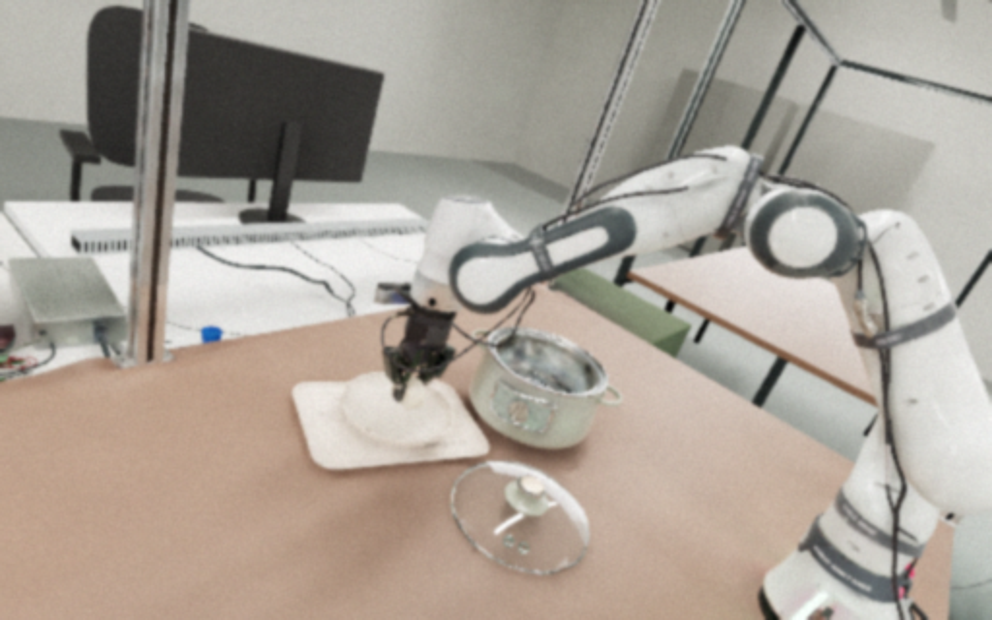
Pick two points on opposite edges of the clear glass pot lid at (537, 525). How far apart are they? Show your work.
True size ~ 22.3 cm
Edges: (453, 483), (586, 550)
Apparent size = sqrt((586 - 453)**2 + (550 - 483)**2) = 149 px
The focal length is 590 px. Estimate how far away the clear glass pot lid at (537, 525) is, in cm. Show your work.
Distance = focal length * true size / apparent size = 590 * 22.3 / 149 = 88.3 cm
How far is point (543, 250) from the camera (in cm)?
75.4
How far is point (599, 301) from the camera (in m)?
2.12
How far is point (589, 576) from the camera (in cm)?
84.5
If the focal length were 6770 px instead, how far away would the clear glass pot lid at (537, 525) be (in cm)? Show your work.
Distance = focal length * true size / apparent size = 6770 * 22.3 / 149 = 1013.2 cm
